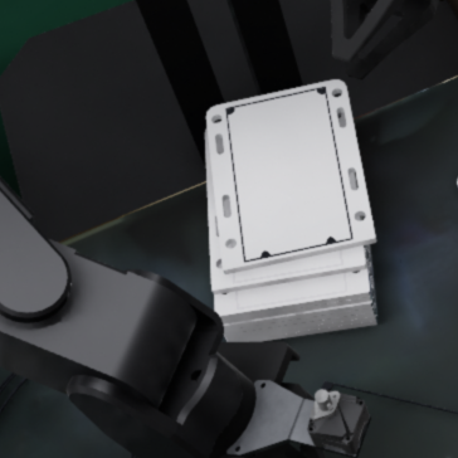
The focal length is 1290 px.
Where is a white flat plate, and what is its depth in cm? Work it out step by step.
Location: (302, 212)
Endpoints: (213, 189), (360, 161)
Apparent span = sqrt((360 - 213)^2 + (189 - 161)^2) = 150 px
Physical span ≈ 10.5 cm
Depth = focal length * physical span / apparent span = 1290 * 10.5 / 150 = 90.3 cm
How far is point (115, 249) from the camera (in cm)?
95.3
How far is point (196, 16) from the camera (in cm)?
176.1
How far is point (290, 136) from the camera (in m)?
0.919
